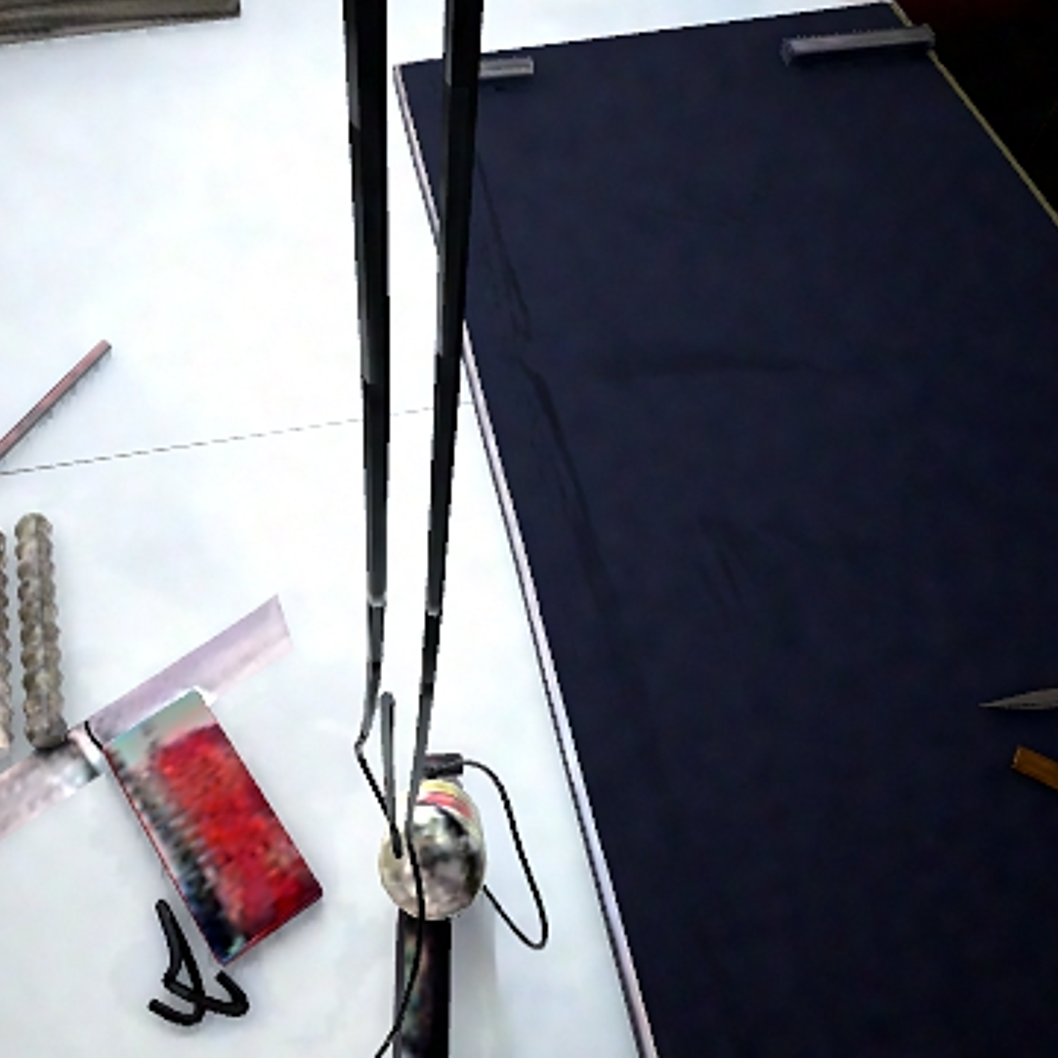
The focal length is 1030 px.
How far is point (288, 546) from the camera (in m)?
1.04
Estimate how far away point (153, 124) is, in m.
1.43
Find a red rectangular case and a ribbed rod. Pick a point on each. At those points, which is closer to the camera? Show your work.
Red rectangular case: at (218, 883), depth: about 84.1 cm
Ribbed rod: at (42, 611), depth: about 97.6 cm
Compare the depths: 84.1 < 97.6
Closer: red rectangular case
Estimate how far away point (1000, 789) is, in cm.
85.3
